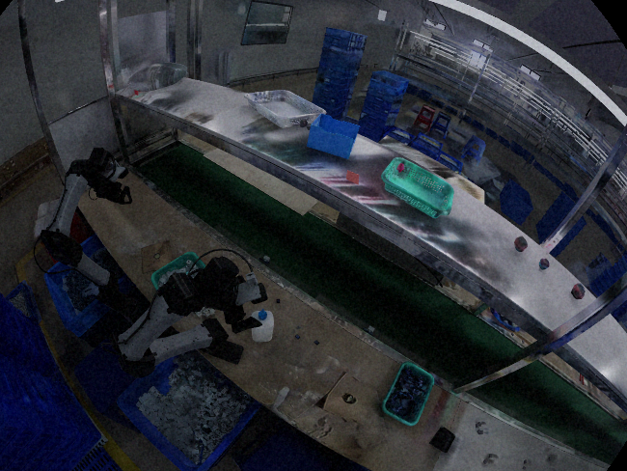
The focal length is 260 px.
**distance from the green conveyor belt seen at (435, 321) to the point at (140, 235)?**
55.9 inches

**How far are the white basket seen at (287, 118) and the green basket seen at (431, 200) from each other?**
20.8 inches

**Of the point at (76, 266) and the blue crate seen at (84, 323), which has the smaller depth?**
the point at (76, 266)

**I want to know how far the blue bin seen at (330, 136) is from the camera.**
29.4 inches

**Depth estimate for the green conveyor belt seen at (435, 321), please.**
40.9 inches

